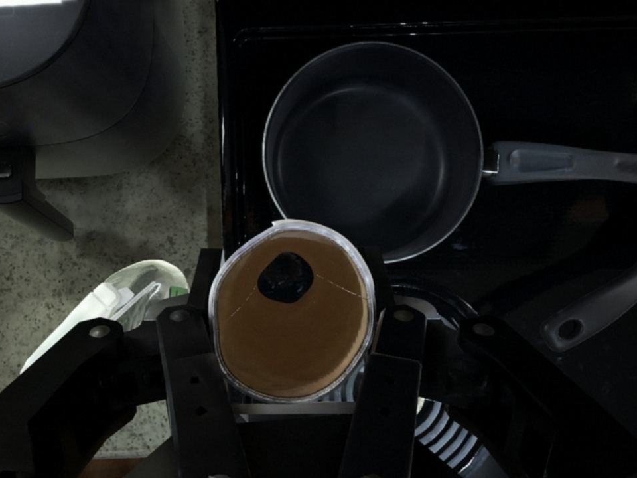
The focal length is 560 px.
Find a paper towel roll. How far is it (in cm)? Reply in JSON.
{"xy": [256, 328], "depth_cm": 25.4}
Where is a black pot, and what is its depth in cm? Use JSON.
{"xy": [392, 126], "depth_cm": 56.9}
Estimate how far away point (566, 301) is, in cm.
58.0
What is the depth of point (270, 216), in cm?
57.9
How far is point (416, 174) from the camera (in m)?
0.568
